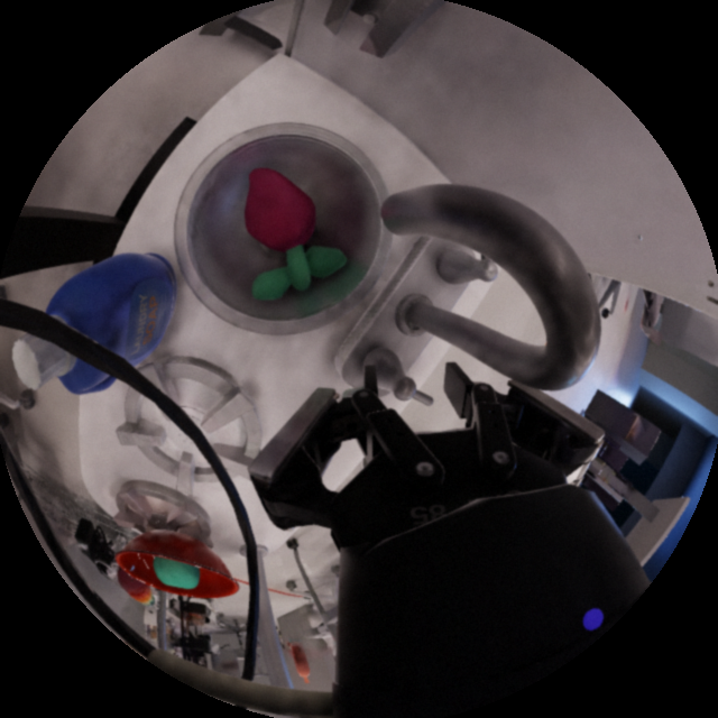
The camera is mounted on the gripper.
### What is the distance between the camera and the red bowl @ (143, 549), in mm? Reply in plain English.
Depth: 135mm.

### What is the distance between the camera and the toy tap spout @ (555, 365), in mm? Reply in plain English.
Depth: 65mm.

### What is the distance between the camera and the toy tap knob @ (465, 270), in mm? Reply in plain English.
Depth: 162mm.

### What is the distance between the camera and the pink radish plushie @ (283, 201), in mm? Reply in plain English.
Depth: 156mm.

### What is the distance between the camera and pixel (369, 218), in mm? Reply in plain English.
Depth: 188mm.

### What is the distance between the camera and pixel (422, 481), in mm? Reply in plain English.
Depth: 64mm.

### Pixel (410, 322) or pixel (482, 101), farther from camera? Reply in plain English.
pixel (410, 322)

